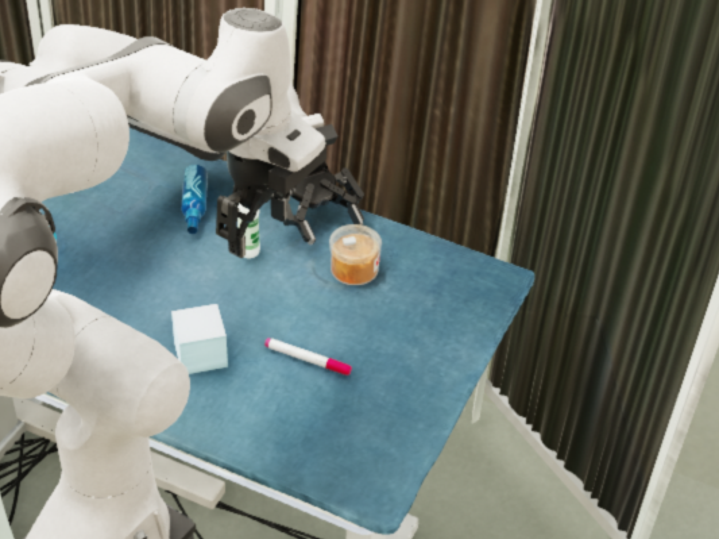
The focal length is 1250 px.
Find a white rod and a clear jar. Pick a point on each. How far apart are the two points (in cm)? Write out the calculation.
White rod: at (292, 351), depth ≈ 192.4 cm
Clear jar: at (358, 273), depth ≈ 203.5 cm
Difference across the image ≈ 15.5 cm
Depth difference = 203.5 − 192.4 = 11.1 cm
Total distance = √(difference across the image² + depth difference²) = √(15.5² + 11.1²) = 19.1 cm
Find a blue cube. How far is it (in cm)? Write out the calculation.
Position in the image: (209, 337)
Opposite edges: (195, 308), (205, 371)
Size in pixels = √((205 − 195)² + (371 − 308)²) = 64 px
Actual size ≈ 9.7 cm
Depth = focal length × actual size ÷ size in pixels = 1250 × 9.7 ÷ 64 = 189.5 cm
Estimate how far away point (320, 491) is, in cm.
175.6
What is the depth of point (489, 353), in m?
1.967
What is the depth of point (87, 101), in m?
1.215
